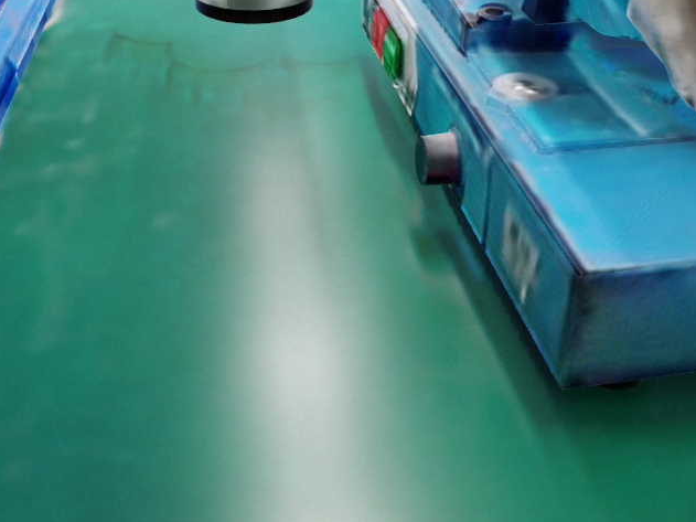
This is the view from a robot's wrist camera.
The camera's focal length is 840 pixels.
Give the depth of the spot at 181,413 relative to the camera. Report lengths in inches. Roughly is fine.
Around 10 inches.
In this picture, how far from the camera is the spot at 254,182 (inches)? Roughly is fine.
Looks like 14 inches.
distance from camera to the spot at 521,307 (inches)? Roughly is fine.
Somewhere near 10 inches.
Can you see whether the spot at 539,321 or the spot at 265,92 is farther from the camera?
The spot at 265,92 is the farther one.
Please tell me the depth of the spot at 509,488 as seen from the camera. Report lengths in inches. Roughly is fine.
It's roughly 9 inches from the lens.
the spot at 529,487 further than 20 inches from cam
nope
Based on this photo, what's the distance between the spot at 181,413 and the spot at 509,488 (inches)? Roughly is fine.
4 inches
